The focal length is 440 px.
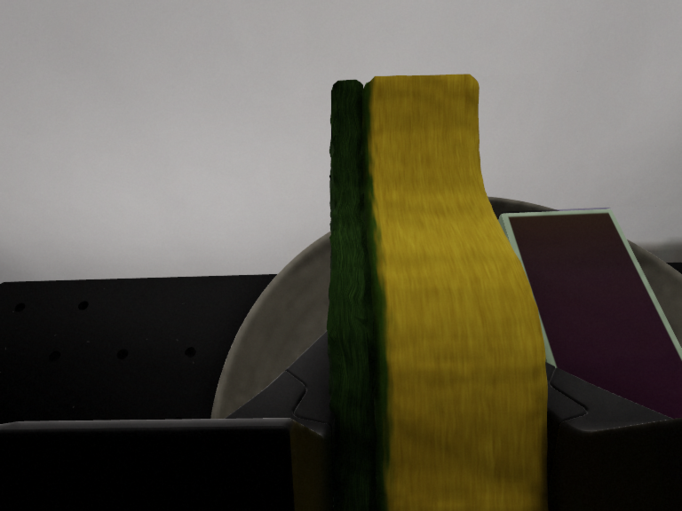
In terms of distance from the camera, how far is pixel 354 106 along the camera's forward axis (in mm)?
87

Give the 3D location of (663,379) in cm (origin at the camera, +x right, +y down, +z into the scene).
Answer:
(8.4, 3.2, 11.4)

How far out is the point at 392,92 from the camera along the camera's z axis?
0.283 ft

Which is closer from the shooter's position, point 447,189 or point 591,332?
point 447,189

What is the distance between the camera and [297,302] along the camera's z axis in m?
0.191

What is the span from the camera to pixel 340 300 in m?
0.064

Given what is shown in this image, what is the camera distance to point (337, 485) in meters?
0.061

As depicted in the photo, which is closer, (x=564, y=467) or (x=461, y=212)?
(x=564, y=467)

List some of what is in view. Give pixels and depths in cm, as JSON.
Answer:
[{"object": "yellow green sponge", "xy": [432, 361], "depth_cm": 5.8}]

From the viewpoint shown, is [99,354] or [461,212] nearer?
[461,212]

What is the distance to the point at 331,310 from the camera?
63 millimetres

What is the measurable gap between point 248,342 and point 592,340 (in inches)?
4.59

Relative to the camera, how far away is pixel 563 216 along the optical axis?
0.146 metres

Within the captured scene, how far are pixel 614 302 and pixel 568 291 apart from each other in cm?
1.2

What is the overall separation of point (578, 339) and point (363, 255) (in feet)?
0.273

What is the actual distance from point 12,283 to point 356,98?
21.3 centimetres

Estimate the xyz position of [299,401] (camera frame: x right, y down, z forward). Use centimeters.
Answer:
(-0.6, 2.1, 6.4)

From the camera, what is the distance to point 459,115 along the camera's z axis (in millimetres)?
87
